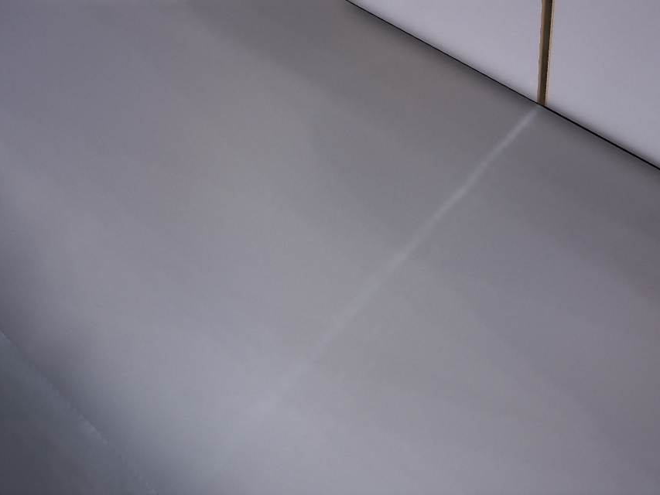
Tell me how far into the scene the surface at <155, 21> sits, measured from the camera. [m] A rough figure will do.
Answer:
Depth: 0.43 metres.
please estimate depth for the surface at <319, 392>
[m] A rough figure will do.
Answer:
The surface at <319, 392> sits about 0.33 metres away.
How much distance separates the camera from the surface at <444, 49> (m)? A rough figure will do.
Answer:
I'd estimate 0.36 metres.
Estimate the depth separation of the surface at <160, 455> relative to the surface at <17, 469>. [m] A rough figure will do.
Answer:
Around 0.07 metres deeper.
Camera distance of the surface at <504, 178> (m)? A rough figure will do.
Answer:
It's about 0.34 metres away.
